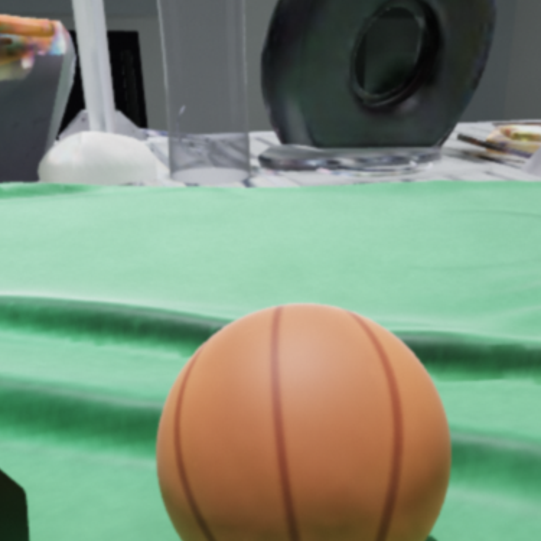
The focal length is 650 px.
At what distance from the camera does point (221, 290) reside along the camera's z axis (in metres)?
0.292

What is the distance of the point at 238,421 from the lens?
4.23 inches

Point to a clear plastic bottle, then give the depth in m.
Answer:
(192, 20), 0.514 m

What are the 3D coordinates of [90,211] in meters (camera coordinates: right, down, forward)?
(-0.119, -0.039, 0.439)

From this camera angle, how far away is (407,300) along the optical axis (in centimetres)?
28.0

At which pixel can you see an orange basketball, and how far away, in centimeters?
[315,424], 10.5 centimeters

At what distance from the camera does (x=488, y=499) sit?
6.26 inches

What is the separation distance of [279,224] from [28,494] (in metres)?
0.265

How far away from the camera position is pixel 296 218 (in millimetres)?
420

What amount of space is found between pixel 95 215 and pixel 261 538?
351mm

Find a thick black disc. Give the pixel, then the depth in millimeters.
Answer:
(374, 46), 668 millimeters

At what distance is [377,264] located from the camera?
13.15 inches

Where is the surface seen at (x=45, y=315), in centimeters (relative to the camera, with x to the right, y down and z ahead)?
(-8.3, 1.7, 24.4)

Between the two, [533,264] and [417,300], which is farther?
[533,264]

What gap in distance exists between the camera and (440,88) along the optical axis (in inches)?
24.69

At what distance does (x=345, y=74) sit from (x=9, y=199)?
321 millimetres

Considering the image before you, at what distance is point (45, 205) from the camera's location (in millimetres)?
454

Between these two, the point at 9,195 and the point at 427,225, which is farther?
the point at 9,195

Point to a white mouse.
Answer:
(61,165)

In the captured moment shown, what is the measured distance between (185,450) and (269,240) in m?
0.268

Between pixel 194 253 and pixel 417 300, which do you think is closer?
pixel 417 300
